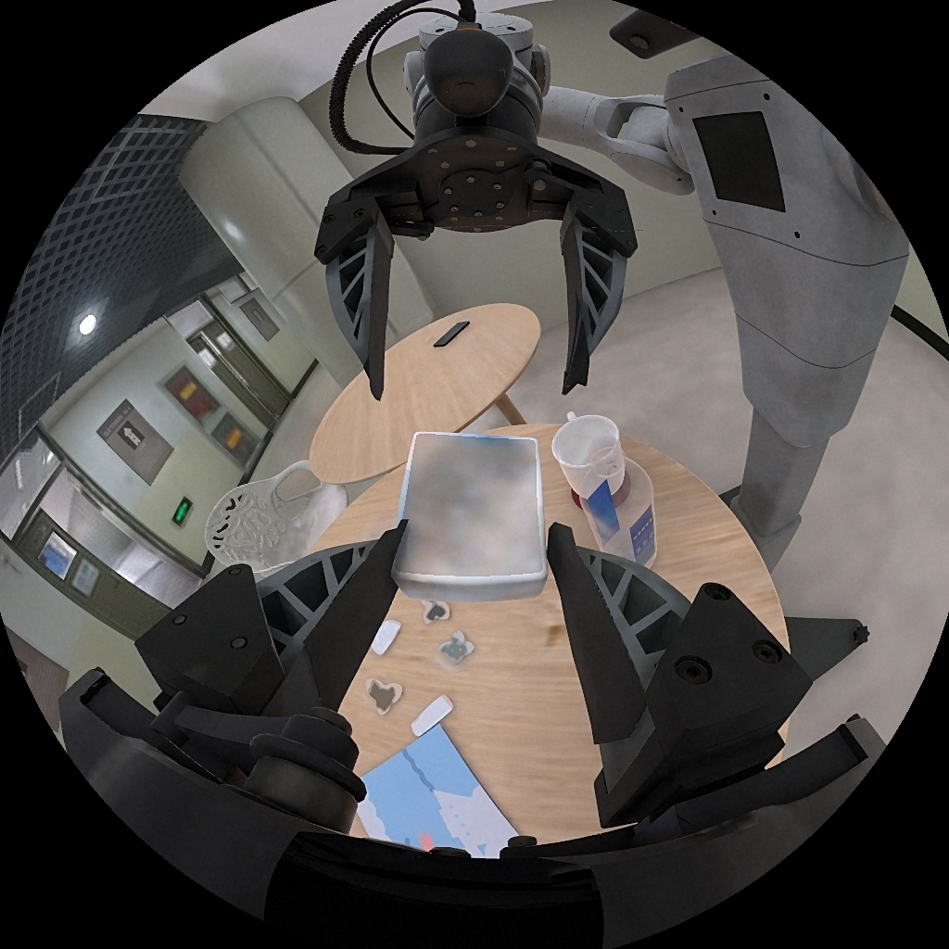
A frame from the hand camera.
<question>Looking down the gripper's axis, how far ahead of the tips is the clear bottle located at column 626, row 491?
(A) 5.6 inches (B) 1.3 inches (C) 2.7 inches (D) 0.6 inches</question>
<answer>A</answer>
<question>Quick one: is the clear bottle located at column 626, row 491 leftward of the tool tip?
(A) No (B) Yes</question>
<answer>A</answer>
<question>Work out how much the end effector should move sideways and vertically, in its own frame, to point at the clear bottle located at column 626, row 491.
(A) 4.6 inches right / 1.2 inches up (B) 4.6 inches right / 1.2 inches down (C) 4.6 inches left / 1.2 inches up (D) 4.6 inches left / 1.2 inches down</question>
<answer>B</answer>
